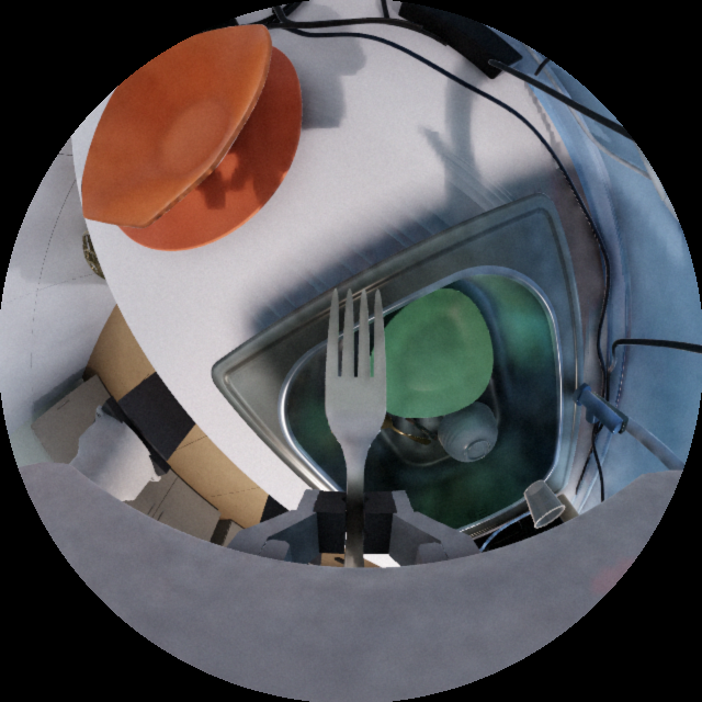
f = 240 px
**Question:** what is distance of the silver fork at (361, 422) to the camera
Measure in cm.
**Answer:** Around 8.6 cm

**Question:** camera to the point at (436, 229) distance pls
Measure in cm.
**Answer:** Around 17.9 cm

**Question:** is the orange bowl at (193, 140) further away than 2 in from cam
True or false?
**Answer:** True

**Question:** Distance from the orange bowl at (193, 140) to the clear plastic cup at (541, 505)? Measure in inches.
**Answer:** Around 26.1 in

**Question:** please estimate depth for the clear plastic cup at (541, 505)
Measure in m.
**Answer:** Around 0.266 m

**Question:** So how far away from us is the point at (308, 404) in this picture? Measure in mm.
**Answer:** Around 335 mm

